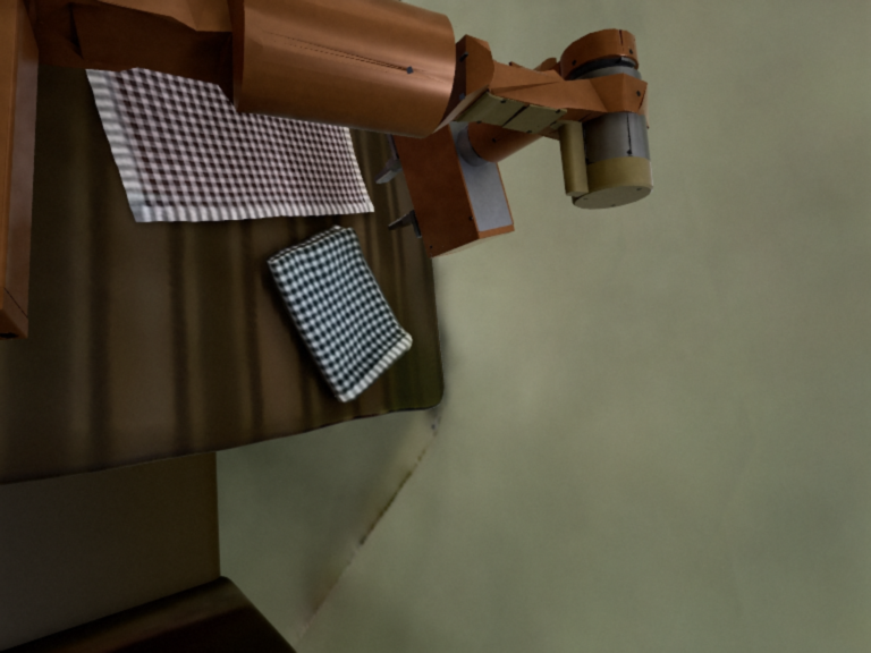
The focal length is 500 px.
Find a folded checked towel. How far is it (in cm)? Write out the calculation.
Location: (340, 278)
Edges: (303, 238), (377, 378)
Apparent size = sqrt((377 - 303)**2 + (378 - 238)**2) = 158 px
Real size ~ 16.4 cm
Distance = focal length * real size / apparent size = 500 * 16.4 / 158 = 51.9 cm
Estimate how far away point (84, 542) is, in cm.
49.1
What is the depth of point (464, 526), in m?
0.698
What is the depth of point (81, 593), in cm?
48.1
